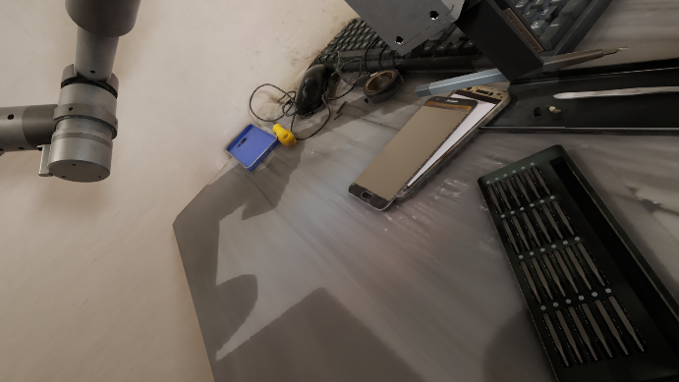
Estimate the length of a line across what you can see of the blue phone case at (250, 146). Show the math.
True span ≈ 7.2 cm
Edge pixels: (237, 161), (267, 130)
Span in pixels = √((267 - 237)² + (161 - 130)²) = 43 px
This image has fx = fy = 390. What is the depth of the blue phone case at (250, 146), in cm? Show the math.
Distance from the camera = focal length · true span / span in pixels = 390 · 7.2 / 43 = 65.3 cm
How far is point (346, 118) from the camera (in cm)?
53.2
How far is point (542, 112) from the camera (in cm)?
32.2
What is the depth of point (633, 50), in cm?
30.9
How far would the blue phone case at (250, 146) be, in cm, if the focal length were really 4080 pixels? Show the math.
Distance from the camera = focal length · true span / span in pixels = 4080 · 7.2 / 43 = 683.2 cm
